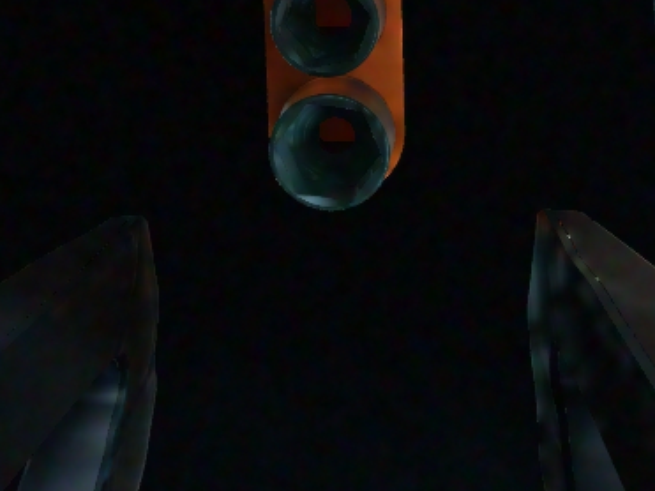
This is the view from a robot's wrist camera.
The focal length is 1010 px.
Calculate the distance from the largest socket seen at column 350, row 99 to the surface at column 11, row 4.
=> Around 60 mm.
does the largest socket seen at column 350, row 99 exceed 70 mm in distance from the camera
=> Yes.
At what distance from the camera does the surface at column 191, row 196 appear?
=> Around 163 mm.
